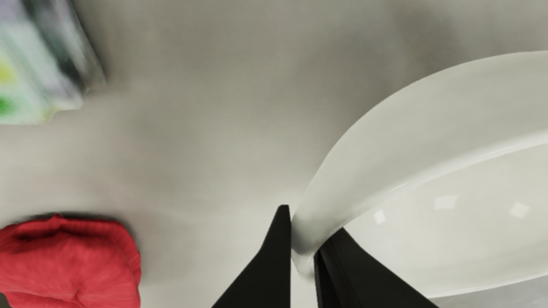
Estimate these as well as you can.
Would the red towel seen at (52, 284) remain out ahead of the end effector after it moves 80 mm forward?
Nope.
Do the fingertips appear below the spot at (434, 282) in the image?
Nope.
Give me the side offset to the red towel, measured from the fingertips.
Just about 127 mm left.
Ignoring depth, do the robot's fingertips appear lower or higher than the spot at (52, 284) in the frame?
The robot's fingertips are higher in the frame.
